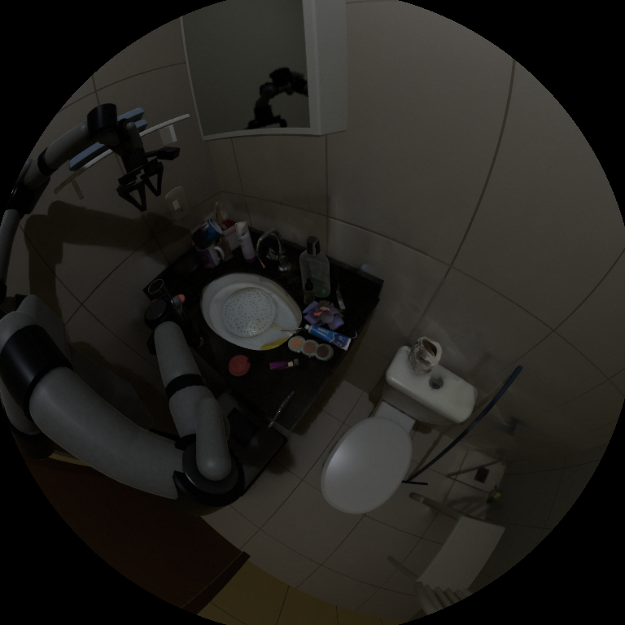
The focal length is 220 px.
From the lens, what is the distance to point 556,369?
0.363 meters

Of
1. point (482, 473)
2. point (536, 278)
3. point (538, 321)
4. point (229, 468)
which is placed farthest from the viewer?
point (482, 473)

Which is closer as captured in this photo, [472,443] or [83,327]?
[83,327]

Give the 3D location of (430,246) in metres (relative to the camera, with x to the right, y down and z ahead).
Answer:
(0.273, -0.152, 0.455)

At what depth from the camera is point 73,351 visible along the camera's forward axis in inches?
10.98

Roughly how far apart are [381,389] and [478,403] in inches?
22.73

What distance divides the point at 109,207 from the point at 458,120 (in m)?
0.883

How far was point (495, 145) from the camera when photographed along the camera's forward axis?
210 mm

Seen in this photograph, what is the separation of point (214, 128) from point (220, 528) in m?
1.902

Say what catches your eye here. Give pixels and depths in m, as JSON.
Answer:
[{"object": "blue printed container", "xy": [210, 234], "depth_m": 0.704}, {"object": "translucent bottle", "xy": [308, 268], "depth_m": 0.613}, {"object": "white brown cylinder", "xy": [417, 360], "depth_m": 0.610}, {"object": "white oval sink", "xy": [254, 278], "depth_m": 0.825}, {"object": "white toilet tank", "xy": [456, 393], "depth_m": 0.613}, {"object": "lilac hair bow", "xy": [319, 310], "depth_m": 0.639}]

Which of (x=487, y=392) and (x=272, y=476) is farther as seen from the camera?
(x=272, y=476)

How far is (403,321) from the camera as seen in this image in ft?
2.278

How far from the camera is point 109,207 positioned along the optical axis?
42.0cm

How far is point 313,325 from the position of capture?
61.3 cm

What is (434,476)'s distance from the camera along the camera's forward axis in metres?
0.992

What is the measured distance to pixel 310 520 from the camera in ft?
2.970

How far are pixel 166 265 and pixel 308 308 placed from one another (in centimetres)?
57.3

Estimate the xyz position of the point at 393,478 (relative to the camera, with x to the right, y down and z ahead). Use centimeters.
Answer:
(34.8, 71.5, 72.9)
